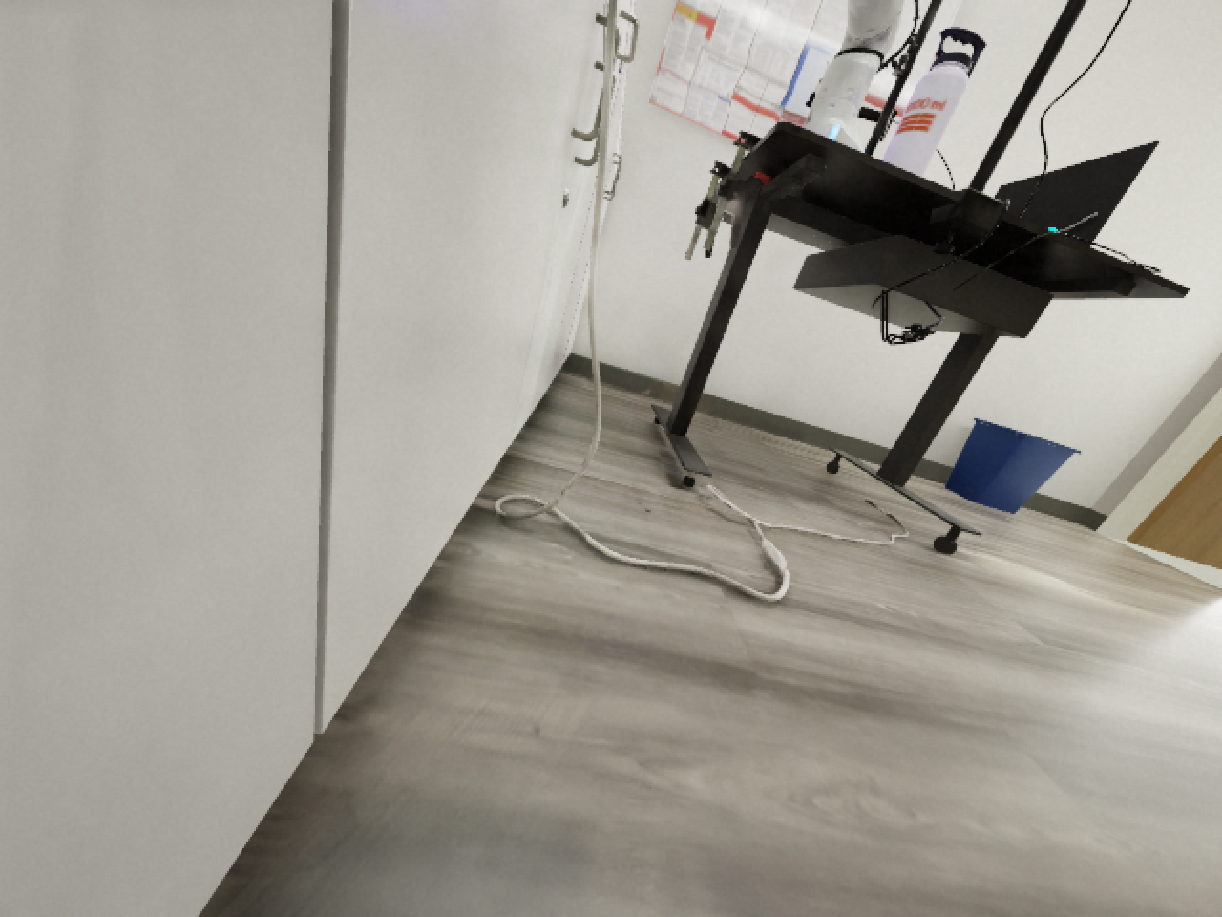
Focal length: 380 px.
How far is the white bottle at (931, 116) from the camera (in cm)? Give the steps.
Actual size ≈ 9.2 cm
Opposite edges: (907, 104), (948, 125)
Size in pixels = √((948 − 907)² + (125 − 104)²) = 46 px
Distance from the camera = focal length × actual size / size in pixels = 380 × 9.2 / 46 = 76.0 cm
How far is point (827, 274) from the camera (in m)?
1.096
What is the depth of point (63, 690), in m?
0.078
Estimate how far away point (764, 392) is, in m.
1.972
